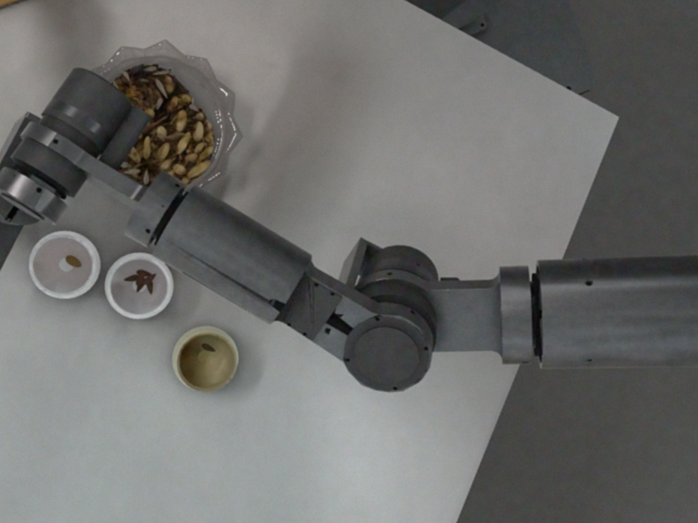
- Please report the distance between the lens and the surface at (x=687, y=295).
- approximately 696mm
- Find the distance between the white cup at (x=72, y=279) and the camera.
- approximately 998mm
- Depth of the surface at (x=472, y=205) from the viewer?
- approximately 1117mm
- Quick one: depth of the surface at (x=184, y=236)?
- approximately 677mm
- Distance from camera to the surface at (x=404, y=248) minus distance to the surface at (x=623, y=340): what is it?
- approximately 123mm
- Let me check the distance from the white cup at (x=72, y=279) to the surface at (x=184, y=236).
- approximately 377mm
- Give me the range from the camera to the surface at (x=514, y=153).
- approximately 1129mm
- From the camera, how far is the surface at (x=445, y=116)?
- approximately 1106mm
